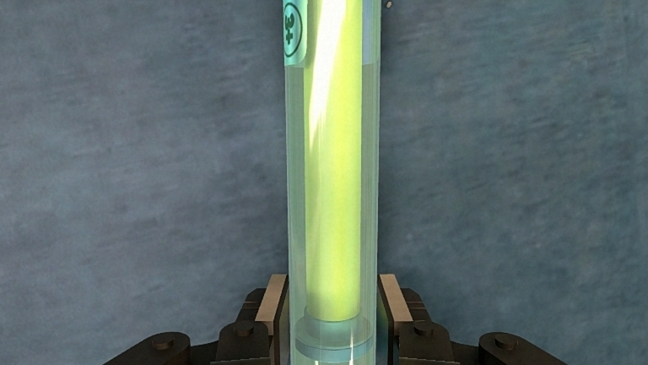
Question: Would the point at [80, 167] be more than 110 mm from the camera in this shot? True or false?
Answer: true

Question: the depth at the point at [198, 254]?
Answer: 168 mm

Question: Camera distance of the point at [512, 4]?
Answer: 152 mm

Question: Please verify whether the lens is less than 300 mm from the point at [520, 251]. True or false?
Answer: true

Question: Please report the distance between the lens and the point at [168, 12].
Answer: 153 mm

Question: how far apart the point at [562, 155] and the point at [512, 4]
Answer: 55 mm

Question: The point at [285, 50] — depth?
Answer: 130 mm

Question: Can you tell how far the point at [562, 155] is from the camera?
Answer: 160 mm

